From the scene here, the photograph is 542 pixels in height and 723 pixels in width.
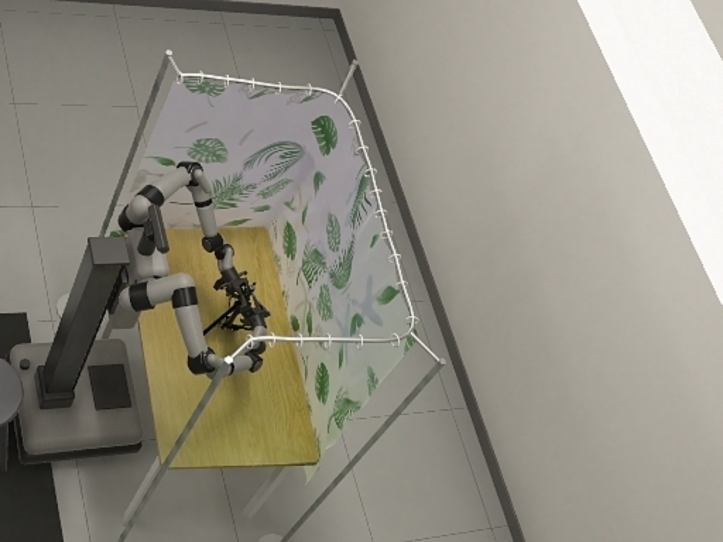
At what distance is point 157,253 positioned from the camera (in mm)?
4080

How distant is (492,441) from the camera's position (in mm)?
5607

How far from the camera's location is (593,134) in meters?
4.859

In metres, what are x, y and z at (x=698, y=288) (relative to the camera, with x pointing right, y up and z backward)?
(1.219, -0.064, -4.356)

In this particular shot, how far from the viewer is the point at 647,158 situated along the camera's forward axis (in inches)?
180.18

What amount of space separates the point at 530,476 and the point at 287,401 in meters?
1.370

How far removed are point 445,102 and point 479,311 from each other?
3.423ft

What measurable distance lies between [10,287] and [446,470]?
2.116 meters

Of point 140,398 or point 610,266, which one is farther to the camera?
point 140,398

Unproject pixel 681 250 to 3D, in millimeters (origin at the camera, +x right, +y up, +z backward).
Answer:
(1177, 75, -4428)

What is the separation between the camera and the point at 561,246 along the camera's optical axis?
5079 mm

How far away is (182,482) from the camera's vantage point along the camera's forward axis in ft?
16.452

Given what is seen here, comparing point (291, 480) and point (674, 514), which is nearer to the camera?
point (674, 514)

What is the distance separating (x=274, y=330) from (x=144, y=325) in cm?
51.3

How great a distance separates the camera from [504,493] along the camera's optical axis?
18.076 feet

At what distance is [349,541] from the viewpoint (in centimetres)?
515.5
